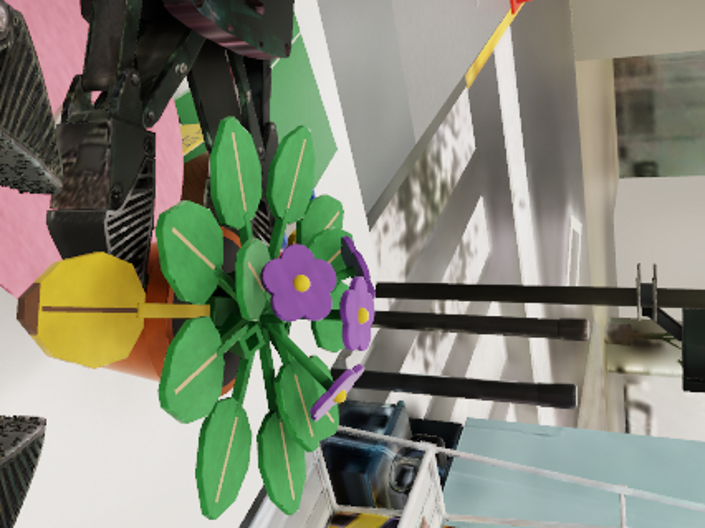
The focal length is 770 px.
Query: How far back from the lens is point column 174, row 83? (in cm) Number only.
Result: 28.6
Query: Which has the larger depth value, point column 25, row 191 or the leaf at column 98, row 328?
Result: leaf at column 98, row 328
Query: By what amount is point column 197, row 187 deeper than point column 187, row 239? (in cm) Number only.
Result: 37.4
Query: If you stretched a string from the potted plant at column 196, row 273 straight to point column 28, row 230, how long would it be? (in cm) Number only.
Result: 20.6
Query: Is distance camera to the potted plant at column 196, row 273 smaller than 54cm? (yes/no)
Result: yes
Query: Let me know how far beyond point column 258, row 260 point column 2, row 331 sits along the viewing direction. (in cm) Number only.
Result: 21.4
Query: distance camera point column 28, row 230
(in cm) Number only.
Result: 41.3
